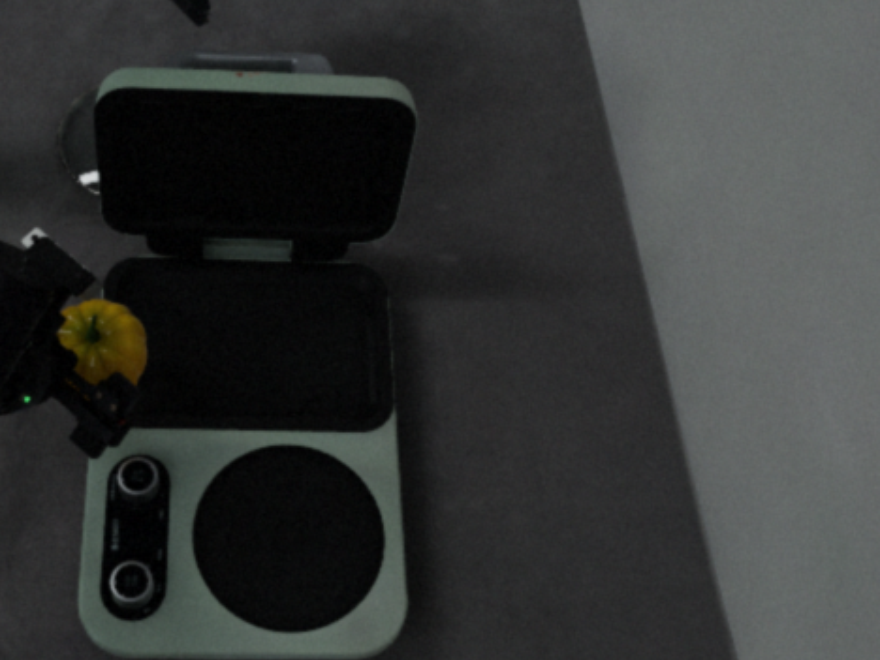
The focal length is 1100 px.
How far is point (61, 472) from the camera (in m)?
0.962
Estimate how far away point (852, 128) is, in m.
0.760
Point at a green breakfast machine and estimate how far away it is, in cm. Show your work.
Location: (222, 514)
Endpoints: (242, 659), (254, 53)
Size in the image = √((254 - 242)² + (659 - 53)²) = 606 px
Actual size ≈ 48.8 cm
Distance = focal length × actual size / size in the image = 1100 × 48.8 / 606 = 88.6 cm
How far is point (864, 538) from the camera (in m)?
0.755
